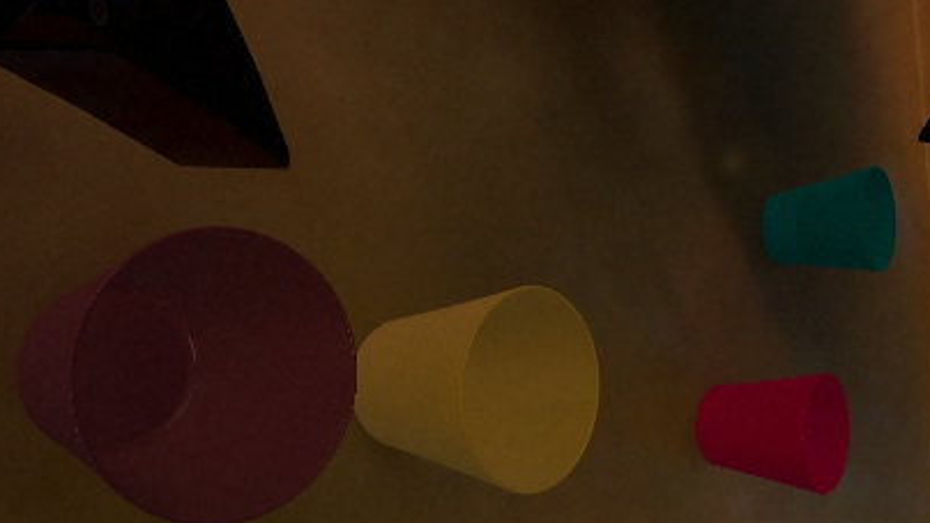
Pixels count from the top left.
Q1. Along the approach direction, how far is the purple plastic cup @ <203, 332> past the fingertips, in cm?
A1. Close to 6.9 cm.

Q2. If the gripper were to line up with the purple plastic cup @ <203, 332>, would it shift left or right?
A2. The answer is left.

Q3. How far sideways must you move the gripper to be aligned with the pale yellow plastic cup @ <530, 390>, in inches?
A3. About 2.2 in right, I think.

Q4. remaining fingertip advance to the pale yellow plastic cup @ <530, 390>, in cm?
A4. Roughly 15.2 cm ahead of the tips.

